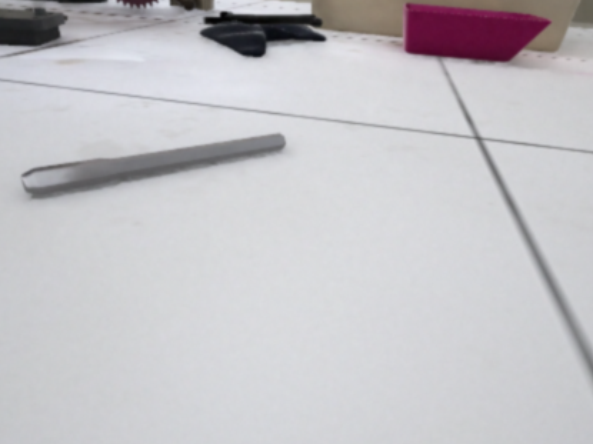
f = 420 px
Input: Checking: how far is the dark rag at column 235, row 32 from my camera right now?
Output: 50.8 cm.
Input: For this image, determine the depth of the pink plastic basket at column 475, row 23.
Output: 48.7 cm.
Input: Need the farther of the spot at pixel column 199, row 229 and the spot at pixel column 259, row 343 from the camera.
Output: The spot at pixel column 199, row 229.
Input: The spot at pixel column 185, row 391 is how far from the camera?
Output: 9.8 cm.
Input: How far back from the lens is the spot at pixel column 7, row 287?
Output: 12.5 cm.
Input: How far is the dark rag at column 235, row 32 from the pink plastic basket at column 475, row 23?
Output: 28.4 cm.
